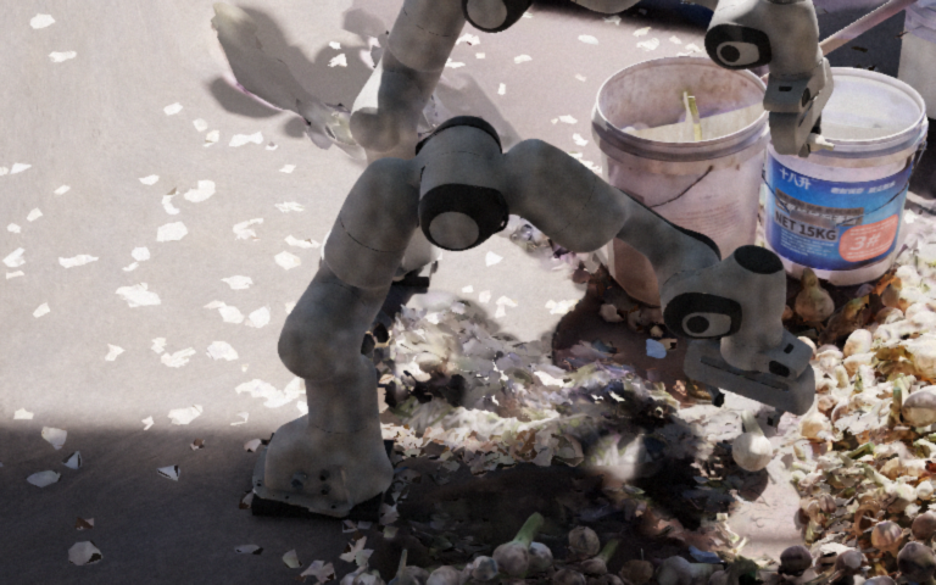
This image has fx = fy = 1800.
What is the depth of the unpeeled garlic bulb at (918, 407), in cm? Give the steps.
Real span: about 5.6 cm
Edges: (918, 391), (918, 427)
Apparent span = 427 - 391 = 36 px
Distance = focal length * real span / apparent span = 1800 * 5.6 / 36 = 280.0 cm
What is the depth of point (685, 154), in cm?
304.6
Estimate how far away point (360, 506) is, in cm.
283.1
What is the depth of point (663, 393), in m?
3.029
